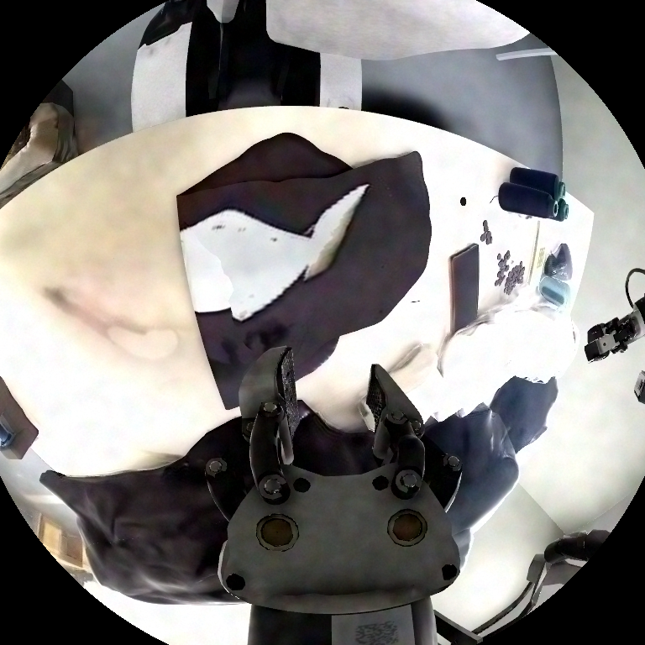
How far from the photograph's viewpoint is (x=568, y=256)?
0.54 meters

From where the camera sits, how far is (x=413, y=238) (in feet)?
0.93

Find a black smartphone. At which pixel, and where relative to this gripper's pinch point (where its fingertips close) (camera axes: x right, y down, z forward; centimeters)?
[469,278], offset (25.1, -10.5, 22.2)

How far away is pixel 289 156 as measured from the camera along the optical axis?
0.20 metres

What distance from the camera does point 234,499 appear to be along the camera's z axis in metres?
0.07

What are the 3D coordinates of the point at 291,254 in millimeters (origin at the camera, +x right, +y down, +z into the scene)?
(-31, -68, 236)

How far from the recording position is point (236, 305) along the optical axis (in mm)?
241

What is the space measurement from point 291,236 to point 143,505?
0.46 meters

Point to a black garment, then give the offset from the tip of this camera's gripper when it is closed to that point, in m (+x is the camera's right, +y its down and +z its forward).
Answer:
(272, 249), offset (-0.054, -0.099, 0.079)

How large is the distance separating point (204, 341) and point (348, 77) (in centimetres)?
69.9

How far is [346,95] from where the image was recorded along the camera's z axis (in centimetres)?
42.3

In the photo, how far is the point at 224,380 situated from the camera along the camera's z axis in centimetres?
27.9

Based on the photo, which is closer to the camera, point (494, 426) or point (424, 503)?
point (424, 503)

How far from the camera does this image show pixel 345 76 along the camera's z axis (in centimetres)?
40.3

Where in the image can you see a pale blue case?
[554,286]

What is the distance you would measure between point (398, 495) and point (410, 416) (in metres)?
0.05

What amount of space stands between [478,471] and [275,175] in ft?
2.28

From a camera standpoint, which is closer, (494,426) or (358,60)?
(358,60)

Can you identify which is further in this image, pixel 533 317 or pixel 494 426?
pixel 494 426

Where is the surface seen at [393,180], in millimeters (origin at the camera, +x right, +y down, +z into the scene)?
(80, -161, 238)
